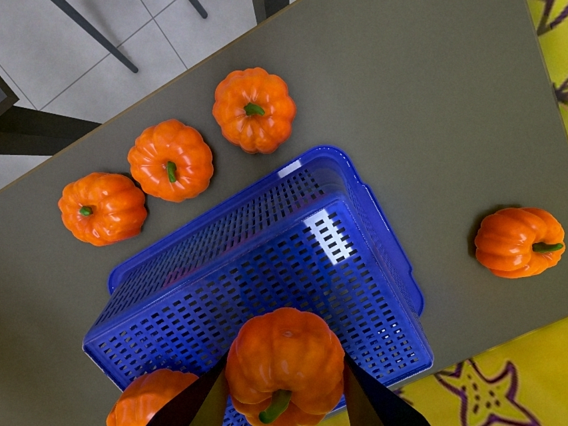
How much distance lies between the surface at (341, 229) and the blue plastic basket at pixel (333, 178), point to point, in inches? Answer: 3.7 inches.
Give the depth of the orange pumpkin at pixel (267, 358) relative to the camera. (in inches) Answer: 5.5 inches.
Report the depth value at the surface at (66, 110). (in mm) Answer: 953 millimeters.
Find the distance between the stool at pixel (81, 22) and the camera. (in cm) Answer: 65.9 centimeters.
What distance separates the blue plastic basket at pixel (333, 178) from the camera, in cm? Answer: 21.5 centimeters.
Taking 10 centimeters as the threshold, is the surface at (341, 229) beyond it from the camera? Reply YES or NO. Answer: YES.
